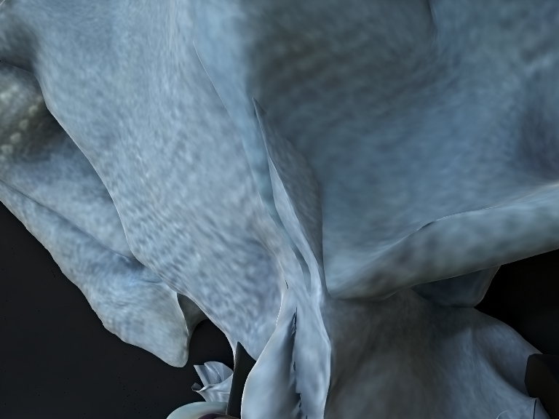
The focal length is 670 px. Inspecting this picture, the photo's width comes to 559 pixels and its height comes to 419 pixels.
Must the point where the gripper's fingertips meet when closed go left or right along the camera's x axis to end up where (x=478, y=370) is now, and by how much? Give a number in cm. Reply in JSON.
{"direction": "right", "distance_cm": 1.9}

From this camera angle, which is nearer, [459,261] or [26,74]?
[459,261]

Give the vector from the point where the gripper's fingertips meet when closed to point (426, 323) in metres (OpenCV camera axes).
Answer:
(0.008, -0.014, -0.008)

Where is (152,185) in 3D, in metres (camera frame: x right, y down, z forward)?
(-0.031, -0.006, 0.162)

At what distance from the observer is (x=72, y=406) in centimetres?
23.3

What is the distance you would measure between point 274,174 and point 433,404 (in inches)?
2.39

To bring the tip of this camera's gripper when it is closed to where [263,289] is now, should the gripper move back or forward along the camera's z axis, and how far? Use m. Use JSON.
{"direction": "back", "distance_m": 0.018}

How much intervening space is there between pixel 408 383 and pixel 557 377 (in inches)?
1.45

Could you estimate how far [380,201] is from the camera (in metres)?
0.134

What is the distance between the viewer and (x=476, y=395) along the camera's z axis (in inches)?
5.82

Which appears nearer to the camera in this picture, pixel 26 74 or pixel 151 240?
pixel 151 240

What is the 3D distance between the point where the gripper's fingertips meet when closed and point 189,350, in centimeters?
7.3

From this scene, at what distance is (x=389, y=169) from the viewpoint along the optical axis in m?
0.140

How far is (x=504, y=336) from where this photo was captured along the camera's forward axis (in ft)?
0.551

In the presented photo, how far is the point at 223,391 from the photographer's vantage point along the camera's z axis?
0.631 ft

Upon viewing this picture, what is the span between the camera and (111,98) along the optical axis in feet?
0.561

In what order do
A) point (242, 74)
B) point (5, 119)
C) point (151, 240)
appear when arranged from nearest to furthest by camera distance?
point (242, 74), point (151, 240), point (5, 119)

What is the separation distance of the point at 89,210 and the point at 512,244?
0.423ft

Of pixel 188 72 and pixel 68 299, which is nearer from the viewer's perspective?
pixel 188 72

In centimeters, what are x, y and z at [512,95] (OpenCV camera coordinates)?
(5.4, -2.6, 15.4)

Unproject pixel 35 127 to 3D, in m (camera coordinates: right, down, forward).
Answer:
(-0.072, -0.024, 0.196)

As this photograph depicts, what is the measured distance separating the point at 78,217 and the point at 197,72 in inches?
3.63

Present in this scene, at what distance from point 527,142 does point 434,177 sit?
2.9 centimetres

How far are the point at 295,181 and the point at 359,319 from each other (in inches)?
1.11

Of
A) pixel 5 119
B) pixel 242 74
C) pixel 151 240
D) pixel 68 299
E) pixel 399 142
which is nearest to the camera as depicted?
pixel 242 74

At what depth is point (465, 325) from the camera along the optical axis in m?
0.163

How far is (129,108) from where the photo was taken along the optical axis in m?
0.167
